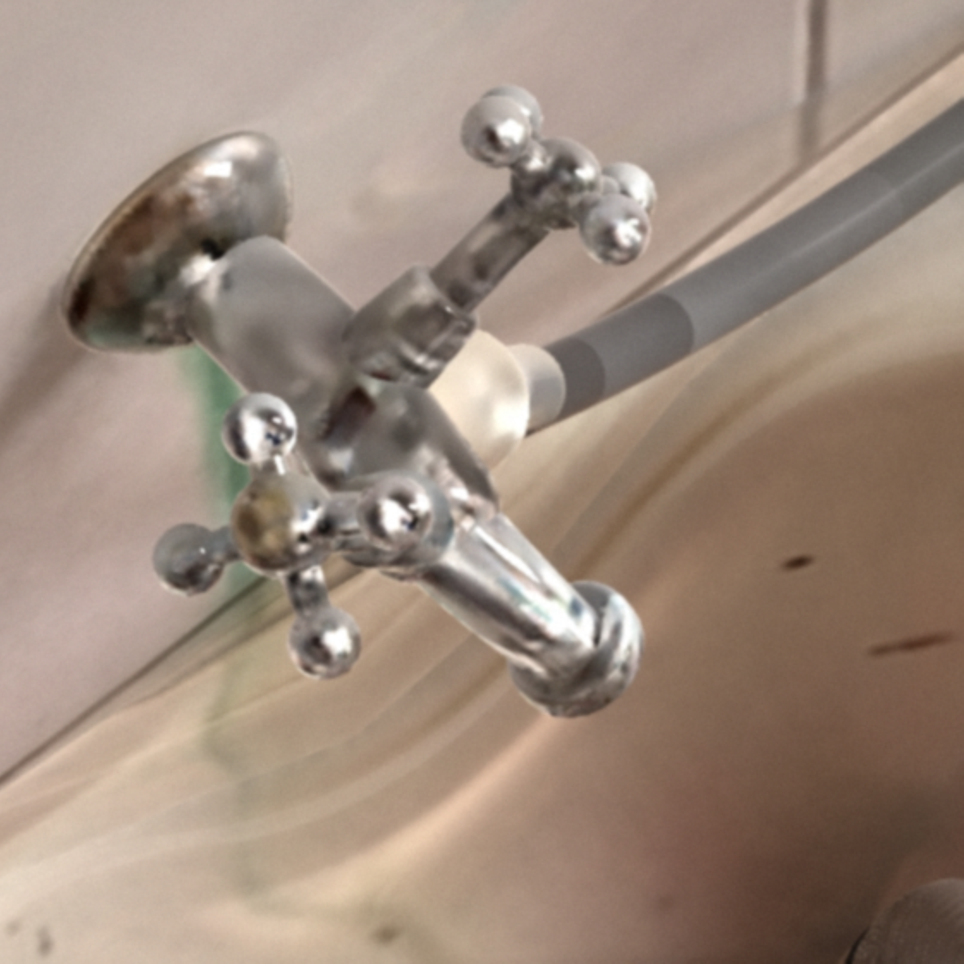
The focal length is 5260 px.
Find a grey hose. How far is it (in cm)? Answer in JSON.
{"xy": [691, 301], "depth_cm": 111.7}
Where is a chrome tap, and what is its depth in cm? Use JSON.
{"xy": [205, 231], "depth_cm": 99.2}
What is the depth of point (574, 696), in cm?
98.5
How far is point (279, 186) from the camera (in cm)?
100.5
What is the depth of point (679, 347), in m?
1.112
